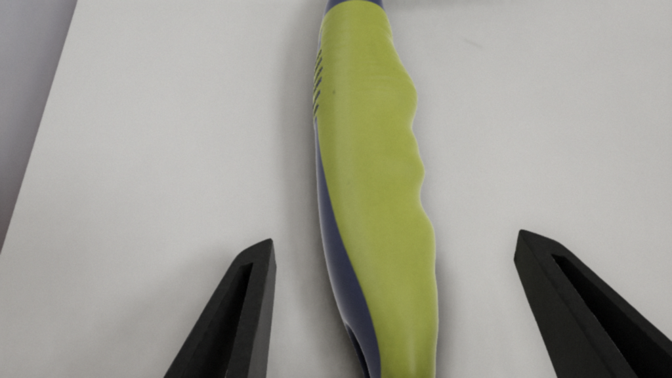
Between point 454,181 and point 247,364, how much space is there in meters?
0.097

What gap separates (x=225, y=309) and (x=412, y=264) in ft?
0.141

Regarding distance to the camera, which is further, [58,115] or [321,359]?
[58,115]

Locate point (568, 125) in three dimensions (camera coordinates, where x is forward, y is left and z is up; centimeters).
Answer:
(17.1, -7.5, 2.1)

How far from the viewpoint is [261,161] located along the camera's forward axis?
164mm

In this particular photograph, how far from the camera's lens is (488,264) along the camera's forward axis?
15.0cm

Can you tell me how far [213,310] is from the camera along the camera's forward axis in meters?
0.098

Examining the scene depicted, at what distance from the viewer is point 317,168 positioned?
0.461ft

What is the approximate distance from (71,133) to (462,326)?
13.2cm

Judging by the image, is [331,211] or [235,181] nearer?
[331,211]

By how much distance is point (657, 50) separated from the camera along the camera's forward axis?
18.6 centimetres

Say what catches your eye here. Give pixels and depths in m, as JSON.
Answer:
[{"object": "brush", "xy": [396, 249], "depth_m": 0.121}]

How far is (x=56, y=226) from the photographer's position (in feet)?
0.504

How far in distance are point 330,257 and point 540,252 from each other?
4.8cm

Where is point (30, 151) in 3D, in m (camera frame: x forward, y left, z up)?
(0.186, 0.107, 0.013)

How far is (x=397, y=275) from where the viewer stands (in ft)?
0.387

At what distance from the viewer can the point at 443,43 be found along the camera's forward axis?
0.611 feet

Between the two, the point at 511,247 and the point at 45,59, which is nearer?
the point at 511,247
